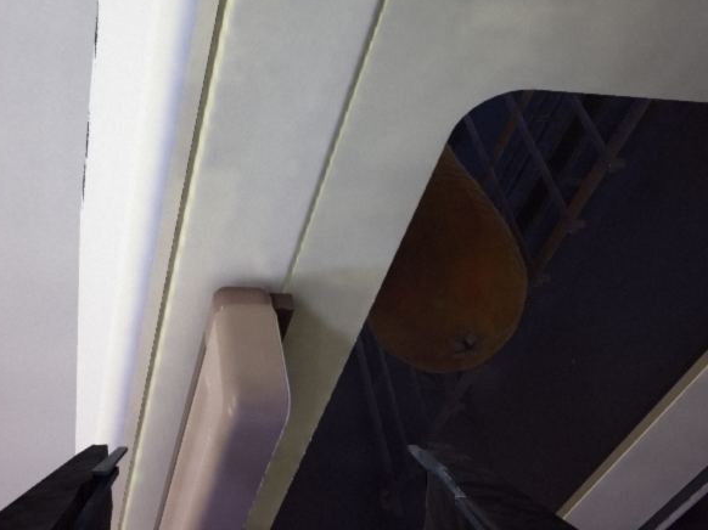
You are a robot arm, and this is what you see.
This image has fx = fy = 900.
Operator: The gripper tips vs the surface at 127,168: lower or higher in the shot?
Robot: lower
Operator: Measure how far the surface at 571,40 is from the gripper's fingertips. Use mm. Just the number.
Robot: 79
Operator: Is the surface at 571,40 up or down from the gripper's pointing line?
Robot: up
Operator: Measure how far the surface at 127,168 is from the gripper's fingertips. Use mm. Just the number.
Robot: 69
